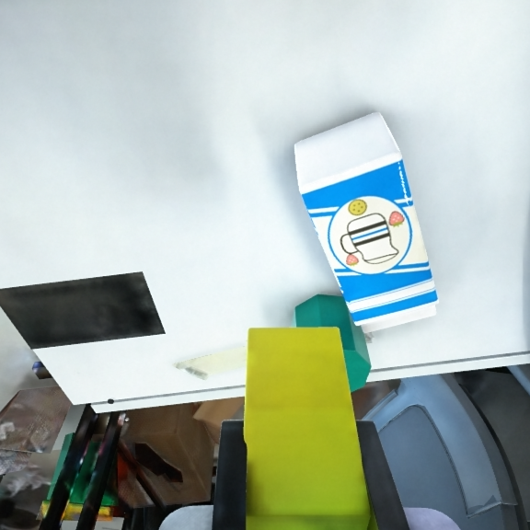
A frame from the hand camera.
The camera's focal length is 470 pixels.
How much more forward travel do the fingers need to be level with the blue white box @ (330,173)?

0.069 meters

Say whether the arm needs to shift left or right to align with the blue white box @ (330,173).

Right

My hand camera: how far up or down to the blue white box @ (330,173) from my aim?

0.060 meters up

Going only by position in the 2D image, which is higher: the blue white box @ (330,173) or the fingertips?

The blue white box @ (330,173)

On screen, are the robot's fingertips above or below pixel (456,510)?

Above

